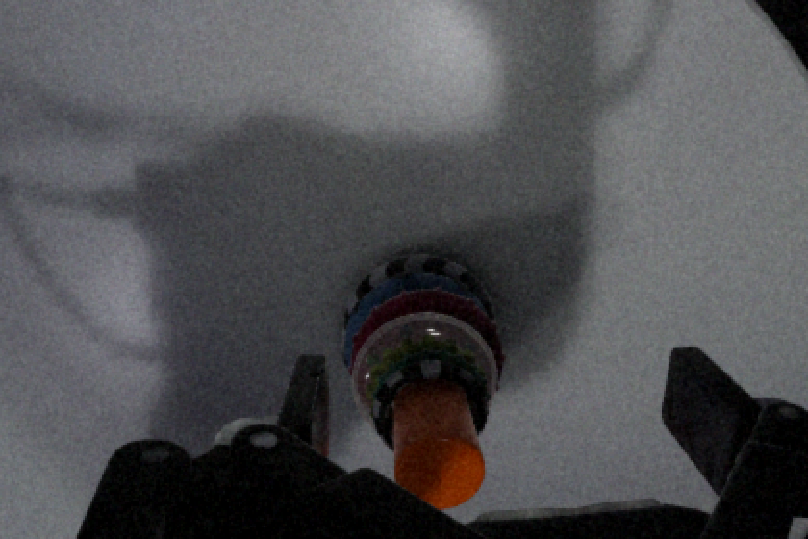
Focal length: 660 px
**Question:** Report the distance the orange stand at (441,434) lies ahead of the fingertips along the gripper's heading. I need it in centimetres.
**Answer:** 8.9 centimetres

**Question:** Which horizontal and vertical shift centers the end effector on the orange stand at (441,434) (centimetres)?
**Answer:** left by 0.4 centimetres, then down by 7.5 centimetres

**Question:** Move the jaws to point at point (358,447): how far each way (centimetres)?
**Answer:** left by 4.6 centimetres, then down by 19.9 centimetres

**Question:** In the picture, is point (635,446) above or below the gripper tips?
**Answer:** below

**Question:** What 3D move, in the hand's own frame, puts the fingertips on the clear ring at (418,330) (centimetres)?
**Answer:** left by 0.8 centimetres, then down by 6.1 centimetres, then forward by 17.7 centimetres

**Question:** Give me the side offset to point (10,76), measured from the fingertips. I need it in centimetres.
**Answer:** left by 29.8 centimetres

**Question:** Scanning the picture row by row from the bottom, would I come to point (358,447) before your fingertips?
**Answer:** yes

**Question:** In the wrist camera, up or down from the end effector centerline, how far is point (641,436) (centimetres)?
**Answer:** down by 19.9 centimetres

